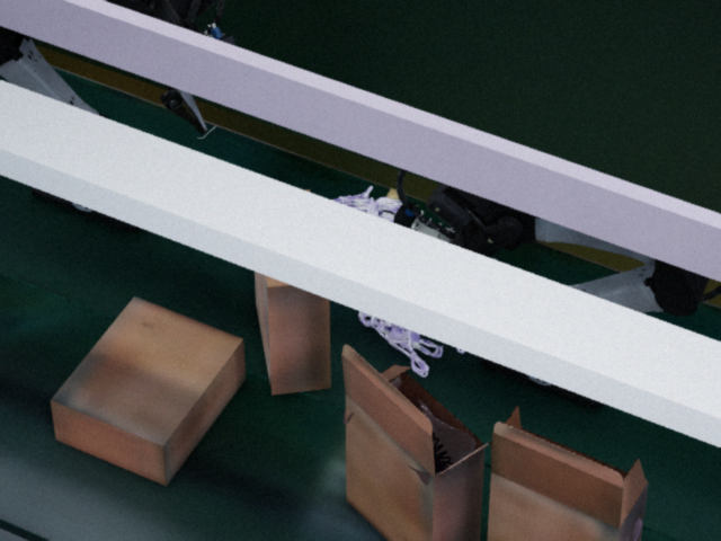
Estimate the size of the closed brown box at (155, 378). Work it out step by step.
Actual size ≈ 25.3 cm
Edge pixels: (97, 457), (198, 321)
Size in pixels = √((198 - 97)² + (457 - 321)²) = 169 px
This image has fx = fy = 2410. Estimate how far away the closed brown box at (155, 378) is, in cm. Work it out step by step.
Distance = focal length × actual size / size in pixels = 2410 × 25.3 / 169 = 360.8 cm
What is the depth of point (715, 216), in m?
3.005
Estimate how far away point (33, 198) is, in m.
3.884
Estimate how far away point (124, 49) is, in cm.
330.7
